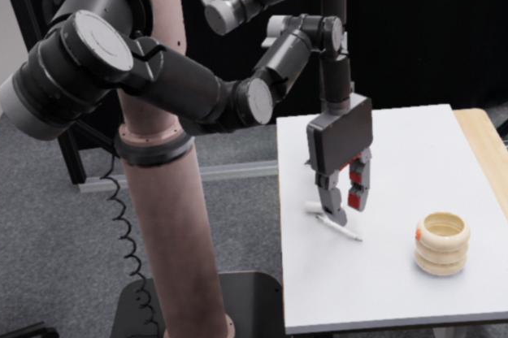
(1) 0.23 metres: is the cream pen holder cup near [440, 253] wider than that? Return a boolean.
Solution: False
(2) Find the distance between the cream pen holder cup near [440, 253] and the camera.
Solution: ~1.22 metres.
